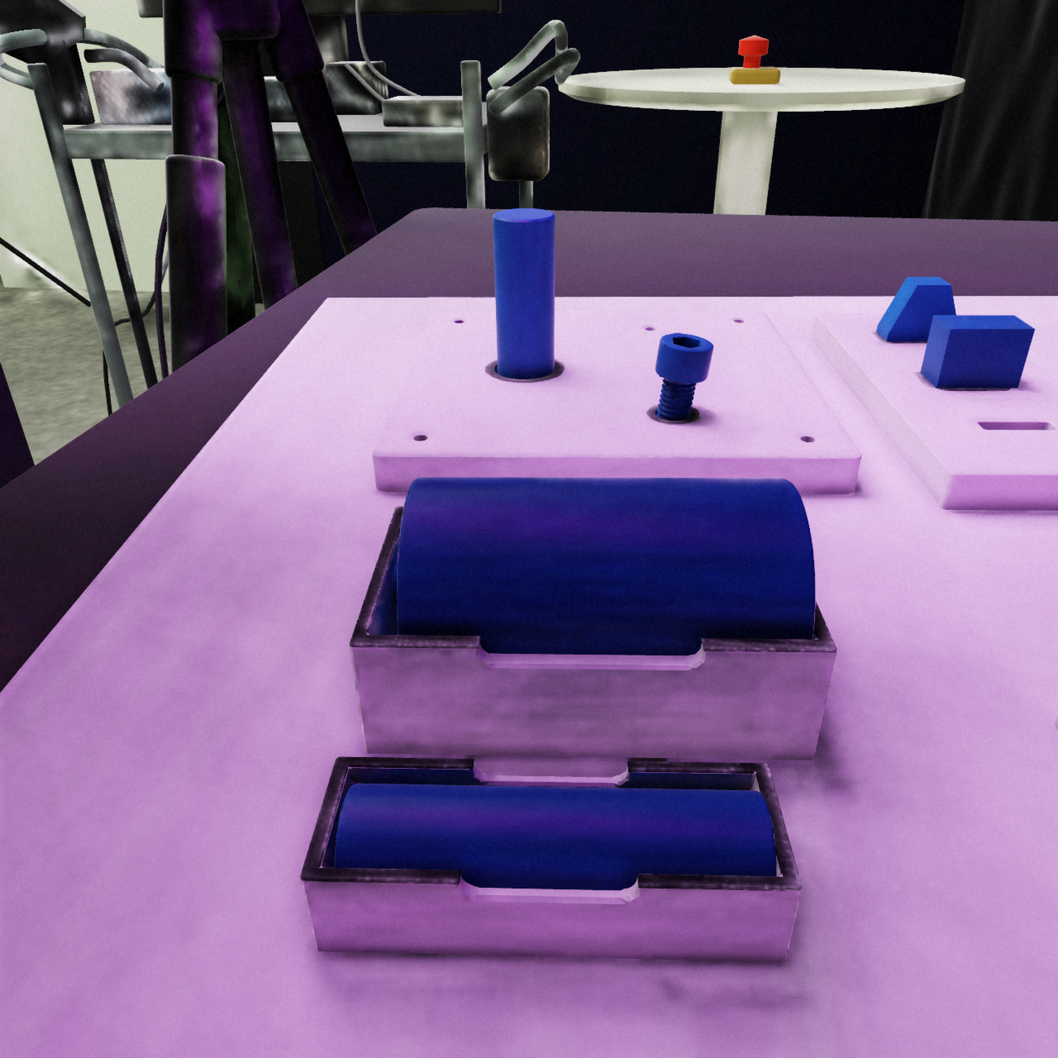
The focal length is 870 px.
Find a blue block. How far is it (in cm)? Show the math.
Position in the image: (955, 354)
Endpoints: (977, 315), (977, 388)
Apparent span = 388 - 315 = 73 px
Real span ≈ 1.9 cm
Depth = focal length * real span / apparent span = 870 * 1.9 / 73 = 22.6 cm
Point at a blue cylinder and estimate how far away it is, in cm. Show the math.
Position in the image: (532, 234)
Endpoints: (524, 208), (524, 379)
Apparent span = 379 - 208 = 171 px
Real span ≈ 4.4 cm
Depth = focal length * real span / apparent span = 870 * 4.4 / 171 = 22.4 cm
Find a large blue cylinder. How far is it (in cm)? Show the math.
Position in the image: (511, 555)
Endpoints: (395, 565), (814, 566)
Apparent span = sqrt((814 - 395)^2 + (566 - 565)^2) = 419 px
Real span ≈ 5.8 cm
Depth = focal length * real span / apparent span = 870 * 5.8 / 419 = 12.0 cm
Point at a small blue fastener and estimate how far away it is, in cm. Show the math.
Position in the image: (682, 374)
Endpoints: (671, 420), (688, 334)
Apparent span = sqrt((688 - 671)^2 + (420 - 334)^2) = 88 px
Real span ≈ 2.1 cm
Depth = focal length * real span / apparent span = 870 * 2.1 / 88 = 20.8 cm
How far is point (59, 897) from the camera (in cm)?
10.8
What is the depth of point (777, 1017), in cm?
9.4
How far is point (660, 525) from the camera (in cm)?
12.2
